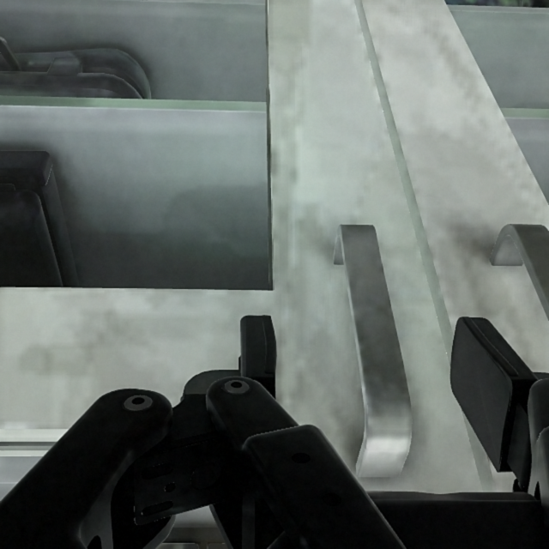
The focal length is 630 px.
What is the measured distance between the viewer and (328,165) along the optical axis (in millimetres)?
312

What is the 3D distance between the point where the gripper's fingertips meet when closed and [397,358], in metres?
0.029

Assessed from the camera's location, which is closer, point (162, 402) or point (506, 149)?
point (162, 402)

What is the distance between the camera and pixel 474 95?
36.7 centimetres

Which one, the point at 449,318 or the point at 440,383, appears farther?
the point at 449,318

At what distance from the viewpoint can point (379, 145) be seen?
327mm

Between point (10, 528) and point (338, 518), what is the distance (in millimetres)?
44

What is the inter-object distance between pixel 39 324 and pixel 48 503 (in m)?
0.154

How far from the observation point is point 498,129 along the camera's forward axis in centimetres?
34.1

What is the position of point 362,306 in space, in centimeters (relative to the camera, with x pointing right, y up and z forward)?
(3.0, -1.1, 21.1)

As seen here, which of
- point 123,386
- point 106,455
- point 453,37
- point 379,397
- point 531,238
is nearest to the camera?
point 106,455

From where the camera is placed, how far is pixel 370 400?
0.184 meters

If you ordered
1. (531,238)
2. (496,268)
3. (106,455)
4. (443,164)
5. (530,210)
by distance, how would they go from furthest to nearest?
(443,164) > (530,210) > (496,268) > (531,238) > (106,455)

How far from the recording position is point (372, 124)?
34.1 centimetres

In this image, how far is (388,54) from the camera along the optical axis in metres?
0.402

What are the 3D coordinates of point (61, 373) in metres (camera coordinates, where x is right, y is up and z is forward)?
(-0.074, -0.034, 0.217)

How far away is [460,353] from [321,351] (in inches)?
2.85

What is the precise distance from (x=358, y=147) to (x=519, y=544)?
259 mm

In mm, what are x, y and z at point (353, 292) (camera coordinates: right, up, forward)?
(27, -6, 215)

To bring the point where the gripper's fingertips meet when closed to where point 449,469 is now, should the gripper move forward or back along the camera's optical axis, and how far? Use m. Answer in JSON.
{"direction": "forward", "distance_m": 0.025}

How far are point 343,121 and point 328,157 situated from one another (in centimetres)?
3.6

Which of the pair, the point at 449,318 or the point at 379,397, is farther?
the point at 449,318

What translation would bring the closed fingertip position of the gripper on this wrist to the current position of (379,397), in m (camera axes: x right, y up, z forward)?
(0.007, -0.017, 0.013)

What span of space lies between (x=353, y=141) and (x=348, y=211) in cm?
5.8

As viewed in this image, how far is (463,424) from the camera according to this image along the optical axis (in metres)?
0.209

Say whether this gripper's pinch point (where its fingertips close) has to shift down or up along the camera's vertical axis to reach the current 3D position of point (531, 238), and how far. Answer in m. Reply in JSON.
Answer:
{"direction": "up", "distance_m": 0.034}

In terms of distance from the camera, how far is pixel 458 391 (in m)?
0.166
